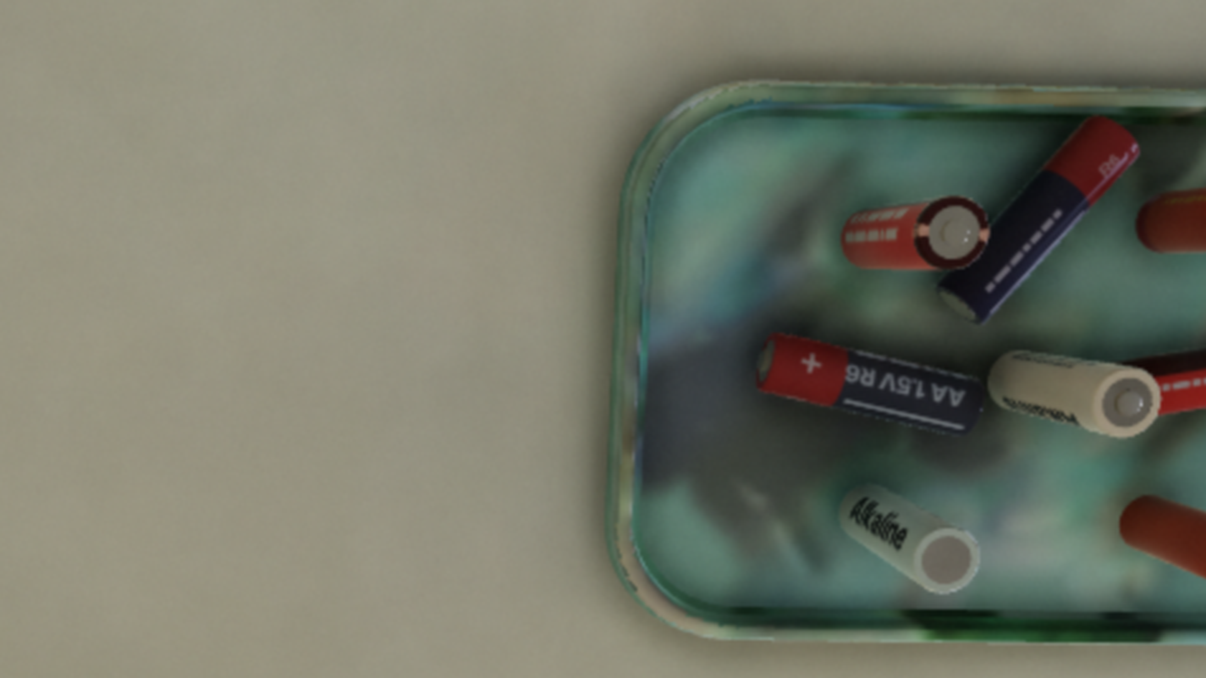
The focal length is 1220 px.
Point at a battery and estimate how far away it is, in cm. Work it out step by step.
Pixel: (900, 519)
Endpoints: (893, 566), (924, 508)
Apparent span = sqrt((924 - 893)**2 + (566 - 508)**2) = 66 px
Real span ~ 1.4 cm
Distance from the camera = focal length * real span / apparent span = 1220 * 1.4 / 66 = 25.9 cm
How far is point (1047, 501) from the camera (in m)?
0.286
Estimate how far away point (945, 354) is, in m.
0.278
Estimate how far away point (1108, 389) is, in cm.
23.2
